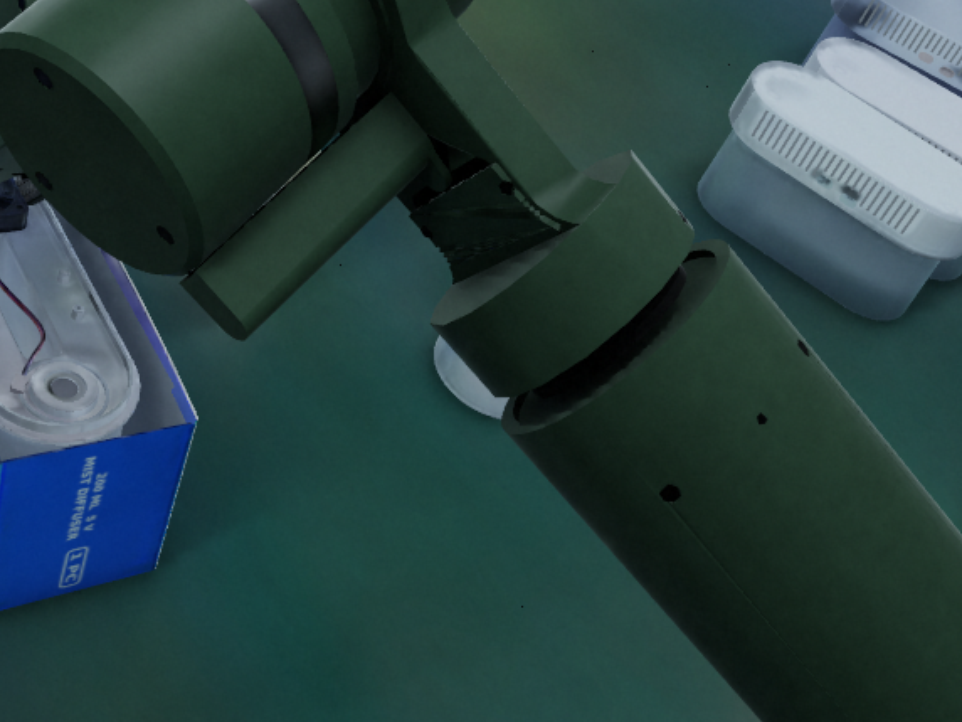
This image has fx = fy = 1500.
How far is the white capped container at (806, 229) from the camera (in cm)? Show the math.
True size ≈ 15.1 cm
Edge pixels: (708, 166), (913, 297)
Size in the image = √((913 − 708)² + (297 − 166)²) = 243 px
Depth = focal length × true size ÷ size in the image = 1500 × 15.1 ÷ 243 = 93.2 cm
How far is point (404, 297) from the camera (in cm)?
82.0
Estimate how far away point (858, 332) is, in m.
0.92
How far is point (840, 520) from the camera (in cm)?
30.9
